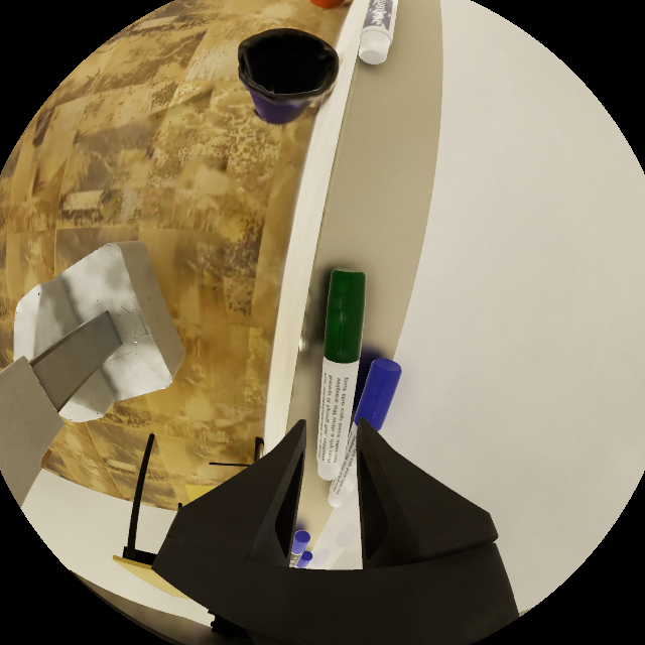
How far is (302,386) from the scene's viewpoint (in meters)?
0.13

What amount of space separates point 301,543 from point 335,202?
0.29 metres

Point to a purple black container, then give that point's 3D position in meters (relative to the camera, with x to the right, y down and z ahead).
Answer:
(281, 65), at (-0.144, -0.909, 0.509)

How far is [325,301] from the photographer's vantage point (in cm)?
11.7

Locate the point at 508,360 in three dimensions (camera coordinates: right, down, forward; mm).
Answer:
(65, 13, 68)

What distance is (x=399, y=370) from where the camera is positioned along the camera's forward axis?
122 mm

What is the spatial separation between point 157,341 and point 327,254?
2.458 feet

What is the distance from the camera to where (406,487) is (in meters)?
0.05

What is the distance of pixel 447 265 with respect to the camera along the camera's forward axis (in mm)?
102

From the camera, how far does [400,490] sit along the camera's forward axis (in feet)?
0.15

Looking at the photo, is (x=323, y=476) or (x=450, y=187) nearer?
(x=450, y=187)

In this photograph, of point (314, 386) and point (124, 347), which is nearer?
point (314, 386)

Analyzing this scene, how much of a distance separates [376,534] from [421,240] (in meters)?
0.14

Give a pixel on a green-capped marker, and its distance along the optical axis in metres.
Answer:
(330,460), 0.133 metres

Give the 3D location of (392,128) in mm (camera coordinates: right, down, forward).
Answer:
(36, -100, 95)

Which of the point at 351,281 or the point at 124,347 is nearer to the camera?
the point at 351,281

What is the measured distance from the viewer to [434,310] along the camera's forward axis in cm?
10.9

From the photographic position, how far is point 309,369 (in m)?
0.13

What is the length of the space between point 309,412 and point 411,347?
0.07 meters
